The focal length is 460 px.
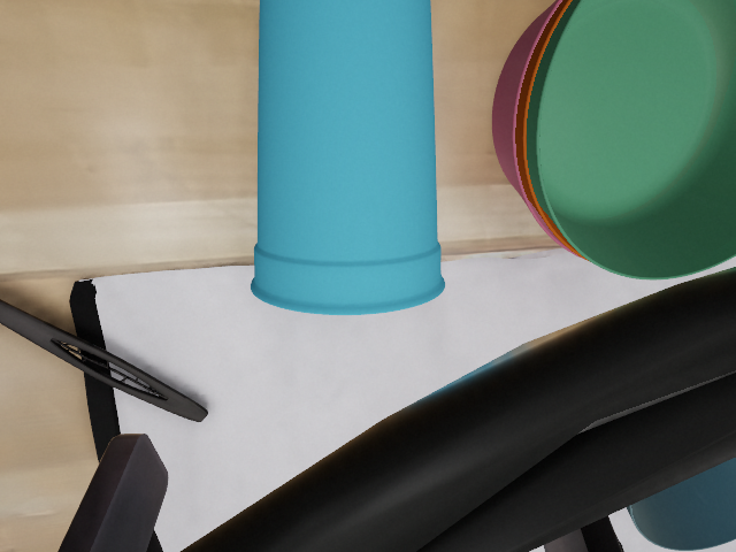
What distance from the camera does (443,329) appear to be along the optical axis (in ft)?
0.78

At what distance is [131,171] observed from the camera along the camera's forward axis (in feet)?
0.62

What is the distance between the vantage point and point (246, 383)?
0.23m

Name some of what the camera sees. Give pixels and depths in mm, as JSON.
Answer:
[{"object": "black utensil", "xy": [169, 396], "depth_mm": 220}, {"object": "pink bowl", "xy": [519, 68], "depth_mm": 163}, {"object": "blue cup", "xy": [375, 184], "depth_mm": 142}]

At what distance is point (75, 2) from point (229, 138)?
6.9 centimetres

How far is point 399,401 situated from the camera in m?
0.25

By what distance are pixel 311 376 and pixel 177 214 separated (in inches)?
4.02

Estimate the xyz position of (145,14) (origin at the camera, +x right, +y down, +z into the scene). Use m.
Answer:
(-0.083, -0.098, 0.171)

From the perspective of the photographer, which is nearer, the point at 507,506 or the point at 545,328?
the point at 507,506

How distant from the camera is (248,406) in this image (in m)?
0.24

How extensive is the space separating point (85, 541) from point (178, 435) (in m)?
0.17

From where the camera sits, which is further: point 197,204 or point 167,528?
point 167,528

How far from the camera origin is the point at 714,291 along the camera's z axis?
23 mm

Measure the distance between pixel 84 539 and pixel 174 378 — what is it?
0.15m

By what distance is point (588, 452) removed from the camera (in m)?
0.02

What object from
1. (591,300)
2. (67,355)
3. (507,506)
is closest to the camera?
(507,506)

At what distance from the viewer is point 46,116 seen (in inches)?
7.01

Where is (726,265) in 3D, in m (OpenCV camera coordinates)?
(0.198, -0.006, 0.253)
